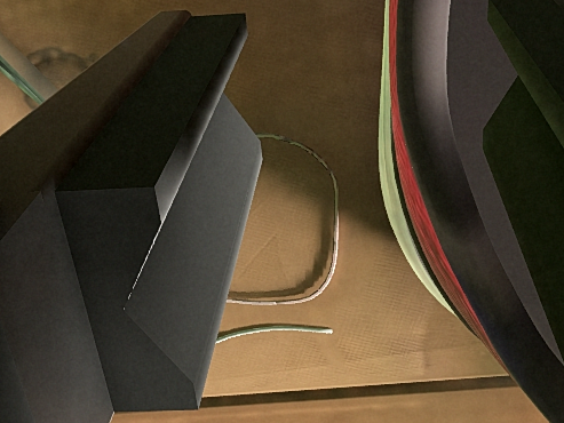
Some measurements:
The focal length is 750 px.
The 3D distance between the point at (530, 284) and the point at (233, 173) comes to 5.3 inches.
In this photo, of the point at (530, 284) and the point at (551, 402), the more distant one is the point at (530, 284).
The straight-line distance between the point at (427, 128) and the point at (535, 397) is 2.0 inches.
